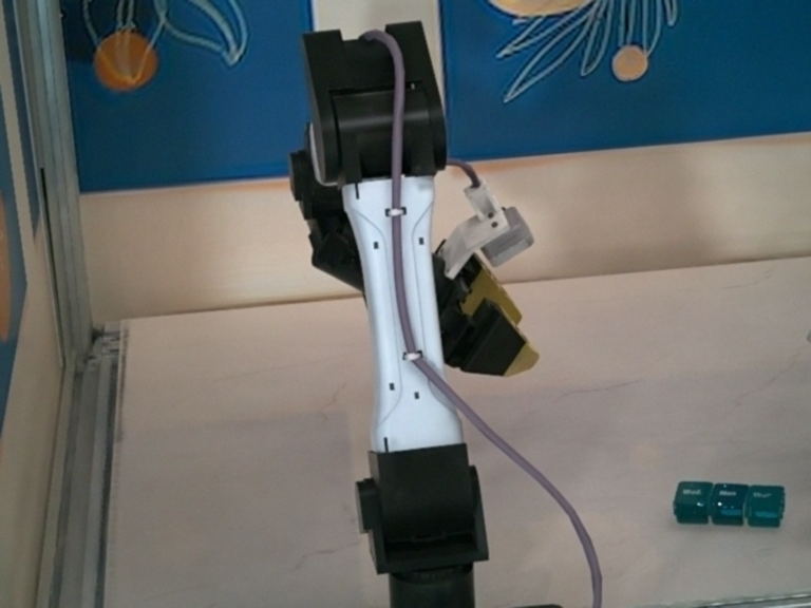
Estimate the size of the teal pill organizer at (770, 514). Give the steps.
Real span: about 9.0 cm
Edge pixels: (672, 501), (785, 507)
Span in the image = sqrt((785 - 672)^2 + (507 - 501)^2) = 113 px
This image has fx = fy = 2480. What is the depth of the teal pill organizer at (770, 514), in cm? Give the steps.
Depth = focal length * real span / span in the image = 2480 * 9.0 / 113 = 197.5 cm
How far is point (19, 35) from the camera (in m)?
2.405
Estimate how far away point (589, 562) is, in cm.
174.2
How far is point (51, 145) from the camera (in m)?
2.451
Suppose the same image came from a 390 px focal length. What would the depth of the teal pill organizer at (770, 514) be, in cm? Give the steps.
Depth = focal length * real span / span in the image = 390 * 9.0 / 113 = 31.1 cm
